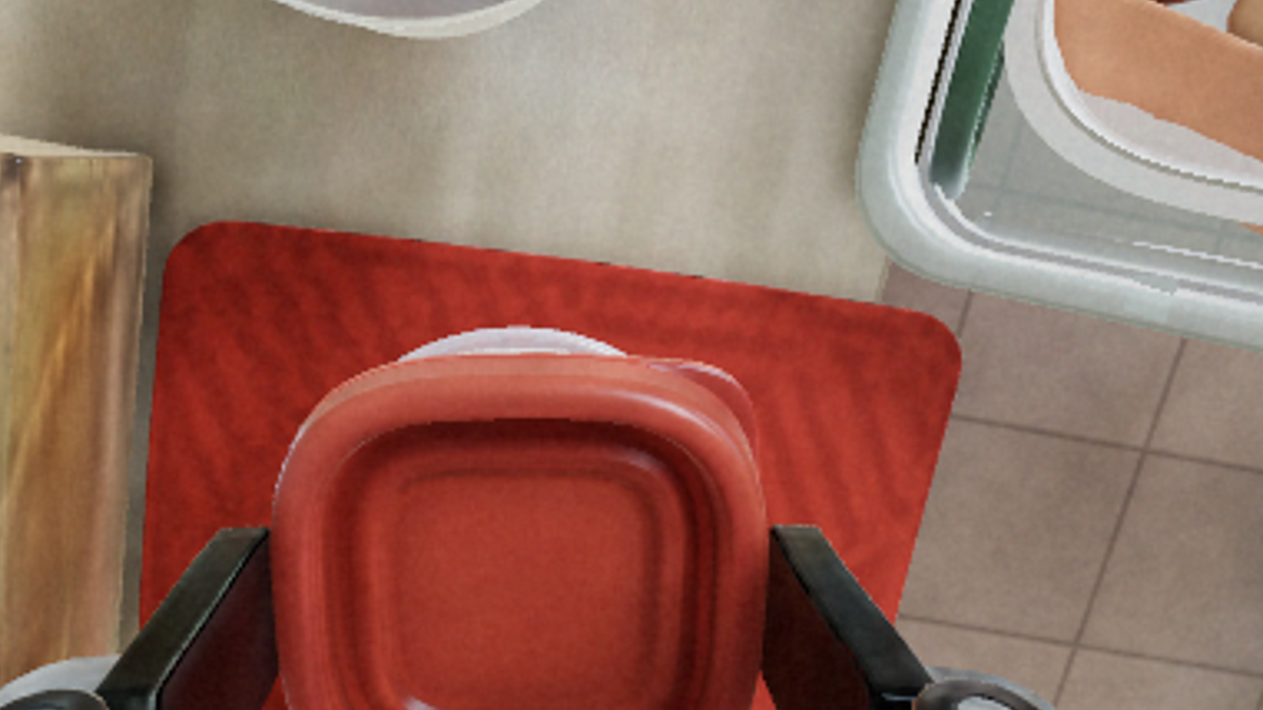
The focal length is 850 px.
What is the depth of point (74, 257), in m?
0.16
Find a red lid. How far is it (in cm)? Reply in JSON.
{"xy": [548, 658], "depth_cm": 12.1}
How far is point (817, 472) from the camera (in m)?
0.20
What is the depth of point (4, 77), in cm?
18.7
